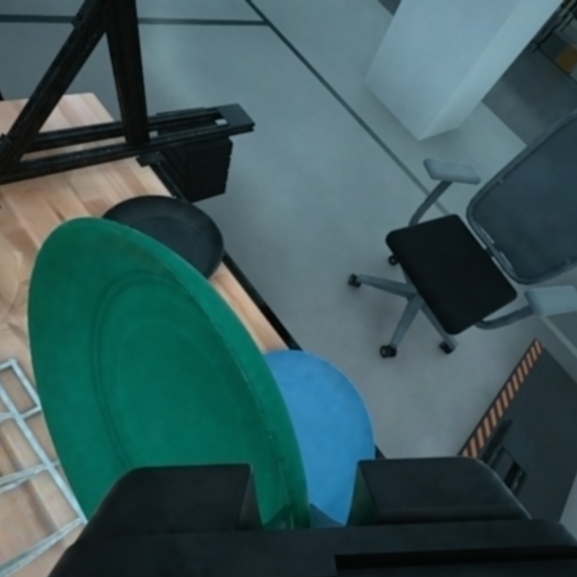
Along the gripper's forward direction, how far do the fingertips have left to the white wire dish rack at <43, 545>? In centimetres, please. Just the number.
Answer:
8.5
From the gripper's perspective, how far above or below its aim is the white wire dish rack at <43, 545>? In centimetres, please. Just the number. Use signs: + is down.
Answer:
13.1
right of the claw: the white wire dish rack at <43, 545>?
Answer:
no
